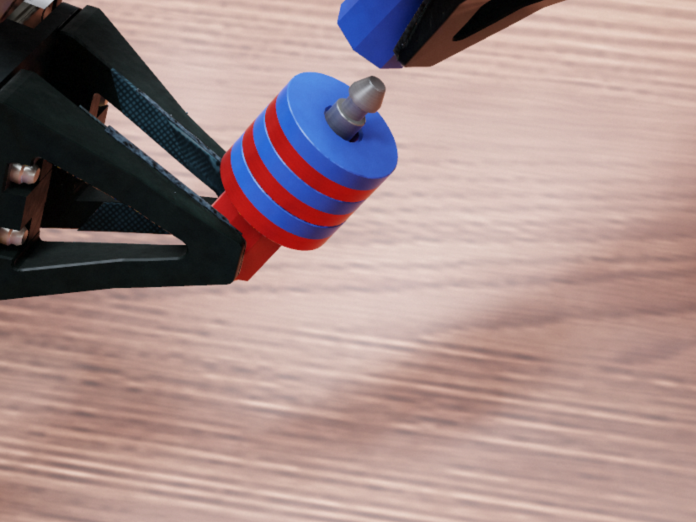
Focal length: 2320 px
Along the viewing direction, how far away is the red-blue ring at 316,155 (meters)?
0.625
Along the viewing direction, how far away is the rod at 368,92 (meters)?
0.629
Along the viewing direction, how far away is the surface at 437,192 (meters)?
0.844
Along the viewing direction, how far away is the surface at 431,364 (meters)?
0.800
Along the viewing direction, how far away is the surface at 554,239 (meters)?
0.830
Along the viewing direction, how far away is the surface at 357,465 (meters)?
0.778
